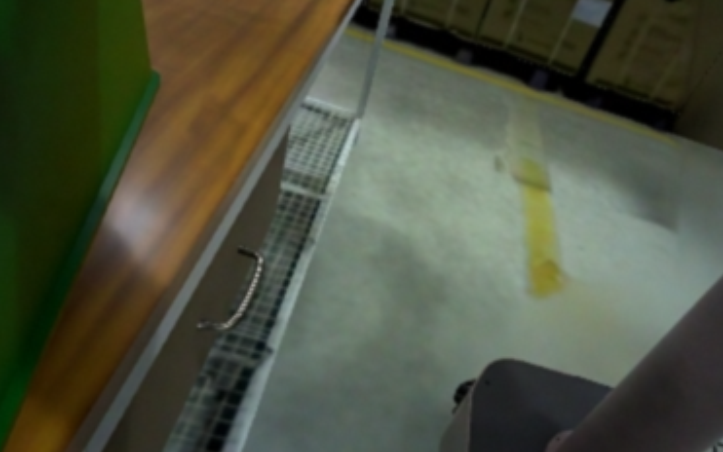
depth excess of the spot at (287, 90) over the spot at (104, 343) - 8.4 in
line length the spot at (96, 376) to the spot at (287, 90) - 11.4 in
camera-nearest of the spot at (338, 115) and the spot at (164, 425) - The spot at (164, 425)
